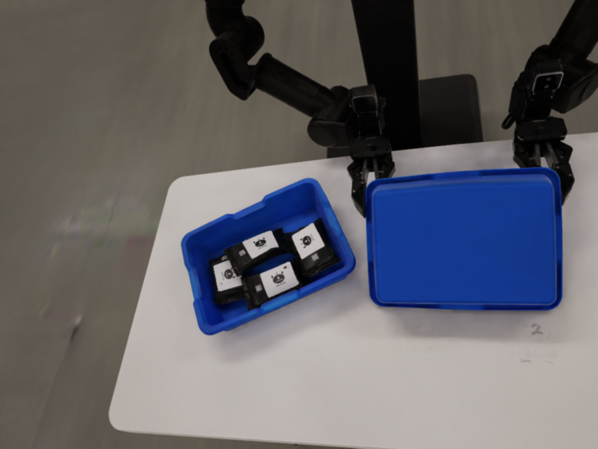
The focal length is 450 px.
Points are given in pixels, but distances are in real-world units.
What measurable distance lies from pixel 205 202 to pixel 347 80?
4.646ft

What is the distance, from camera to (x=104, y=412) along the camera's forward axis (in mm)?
1698

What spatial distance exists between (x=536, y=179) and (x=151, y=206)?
1.830 meters

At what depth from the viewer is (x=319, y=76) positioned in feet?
7.579

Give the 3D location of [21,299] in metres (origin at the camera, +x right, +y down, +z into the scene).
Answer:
(-1.306, 0.350, 2.095)

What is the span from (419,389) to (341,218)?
37.3 cm

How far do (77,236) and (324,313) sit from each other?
176.3 cm

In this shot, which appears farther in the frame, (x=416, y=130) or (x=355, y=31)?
(x=355, y=31)

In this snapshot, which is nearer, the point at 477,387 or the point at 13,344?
the point at 477,387

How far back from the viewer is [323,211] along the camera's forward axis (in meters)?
0.921

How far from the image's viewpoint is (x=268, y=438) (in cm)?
77.5

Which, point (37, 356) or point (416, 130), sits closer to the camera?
point (416, 130)

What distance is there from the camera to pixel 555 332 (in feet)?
2.422

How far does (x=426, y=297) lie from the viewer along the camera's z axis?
73.6 centimetres

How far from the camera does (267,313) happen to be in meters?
0.877

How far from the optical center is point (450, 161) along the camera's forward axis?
95.5 cm

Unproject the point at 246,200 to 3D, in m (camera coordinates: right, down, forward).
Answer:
(-0.123, -0.057, 1.050)

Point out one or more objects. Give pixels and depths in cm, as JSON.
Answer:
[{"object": "blue bin", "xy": [477, 267], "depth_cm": 70.9}, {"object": "black package", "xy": [267, 248], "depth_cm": 91.0}]
